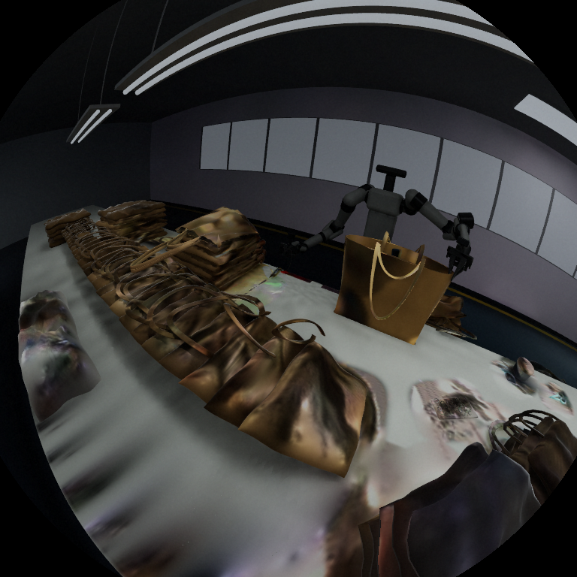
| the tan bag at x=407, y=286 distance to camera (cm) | 68.4 |
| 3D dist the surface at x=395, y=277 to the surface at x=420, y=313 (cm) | 18.4 |
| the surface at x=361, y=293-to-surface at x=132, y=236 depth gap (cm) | 39.7 |
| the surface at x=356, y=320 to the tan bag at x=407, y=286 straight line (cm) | 24.2 |
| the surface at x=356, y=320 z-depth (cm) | 84.1 |
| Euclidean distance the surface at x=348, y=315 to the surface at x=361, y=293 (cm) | 11.2 |
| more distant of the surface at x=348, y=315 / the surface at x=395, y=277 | surface at x=348, y=315 |
